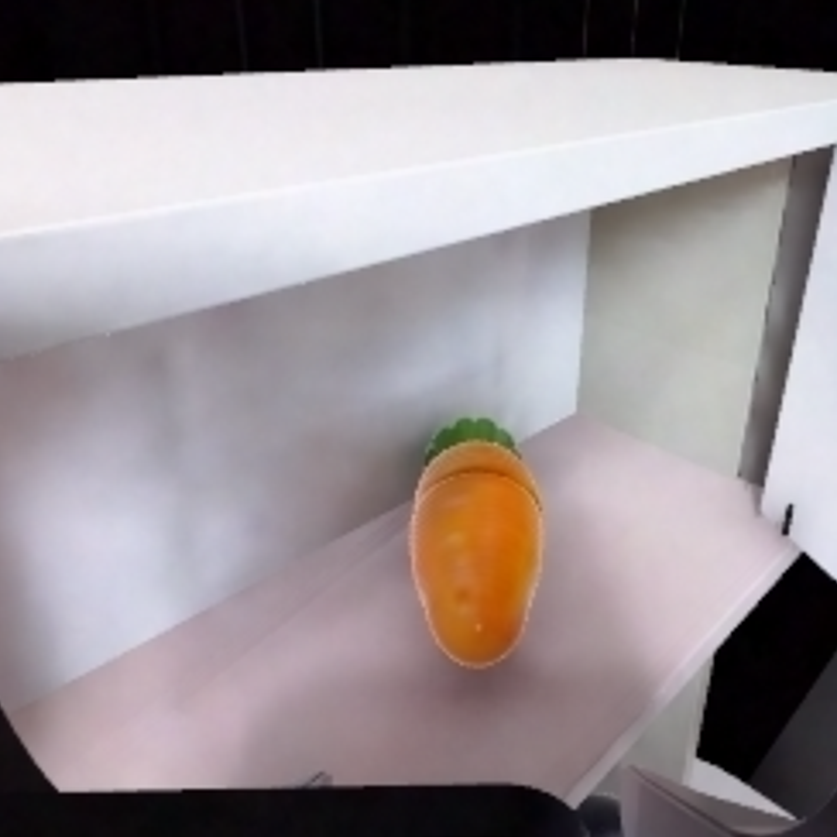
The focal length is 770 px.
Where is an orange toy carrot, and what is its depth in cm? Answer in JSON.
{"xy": [478, 519], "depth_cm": 19.1}
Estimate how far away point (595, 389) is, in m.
0.31
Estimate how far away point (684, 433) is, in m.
0.28
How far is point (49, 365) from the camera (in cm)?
16.1
